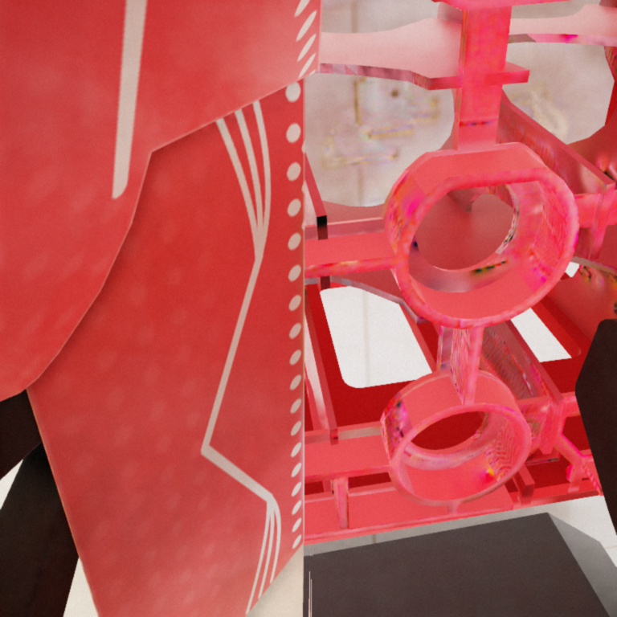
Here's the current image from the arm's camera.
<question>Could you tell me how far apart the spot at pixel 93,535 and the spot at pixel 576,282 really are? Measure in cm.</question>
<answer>24.9</answer>
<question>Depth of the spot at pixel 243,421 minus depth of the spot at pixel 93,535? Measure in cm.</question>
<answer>2.3</answer>
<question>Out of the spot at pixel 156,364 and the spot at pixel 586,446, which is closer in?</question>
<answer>spot at pixel 156,364</answer>
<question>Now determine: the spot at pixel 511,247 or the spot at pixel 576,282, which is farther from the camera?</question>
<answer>spot at pixel 576,282</answer>
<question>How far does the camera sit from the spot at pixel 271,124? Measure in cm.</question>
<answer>7.8</answer>
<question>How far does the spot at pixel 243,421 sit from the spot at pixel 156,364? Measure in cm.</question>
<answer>2.7</answer>
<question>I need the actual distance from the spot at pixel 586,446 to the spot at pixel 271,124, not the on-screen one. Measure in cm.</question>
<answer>18.4</answer>
